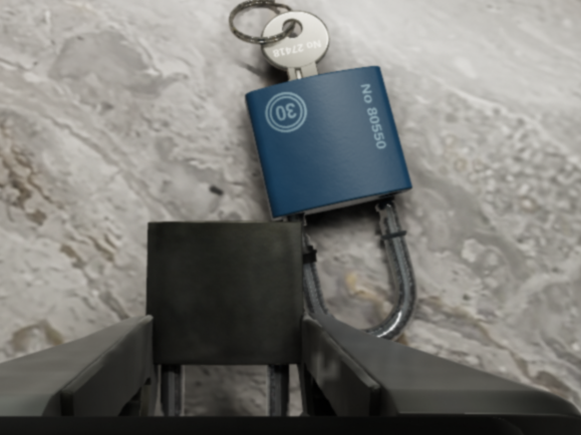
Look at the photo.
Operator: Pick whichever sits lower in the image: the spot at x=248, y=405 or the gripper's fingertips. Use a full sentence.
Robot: In the image, the spot at x=248, y=405 appears lower than the gripper's fingertips.
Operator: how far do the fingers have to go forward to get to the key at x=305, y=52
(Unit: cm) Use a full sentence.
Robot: Along the gripper's pointing direction, the key at x=305, y=52 lies ahead of the fingertips by 6.4 centimeters.
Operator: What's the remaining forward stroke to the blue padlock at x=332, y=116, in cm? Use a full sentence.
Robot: The axial distance from the jaws to the blue padlock at x=332, y=116 is 5.0 centimeters.
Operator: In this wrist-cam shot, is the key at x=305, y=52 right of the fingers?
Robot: yes
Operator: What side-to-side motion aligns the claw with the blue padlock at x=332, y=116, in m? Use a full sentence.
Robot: The side offset from the fingertips to the blue padlock at x=332, y=116 works out to 0.027 meters to the right.
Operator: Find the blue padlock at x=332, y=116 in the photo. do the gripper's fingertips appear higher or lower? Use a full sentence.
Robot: In the photo, the gripper's fingertips appear lower than the blue padlock at x=332, y=116.
